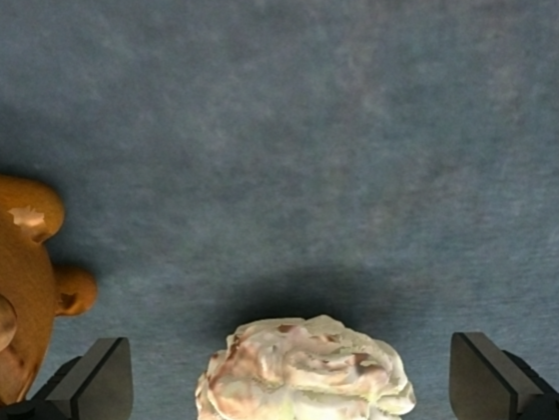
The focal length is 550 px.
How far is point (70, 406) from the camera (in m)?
0.109
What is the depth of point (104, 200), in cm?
26.4
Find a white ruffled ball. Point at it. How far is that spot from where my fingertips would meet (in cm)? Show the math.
Where the fingertips would meet: at (289, 359), depth ≈ 15.2 cm
White ruffled ball: at (347, 404), depth ≈ 27.2 cm
Forward = object depth − fingertip depth = 27.2 − 15.2 = 12.0 cm
Right of the fingertips ≈ 3.3 cm
Down from the fingertips ≈ 4.9 cm
Total distance = √(forward² + right² + down²) = √(12.0² + 3.3² + 4.9²) = 13.4 cm
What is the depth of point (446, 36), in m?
0.201
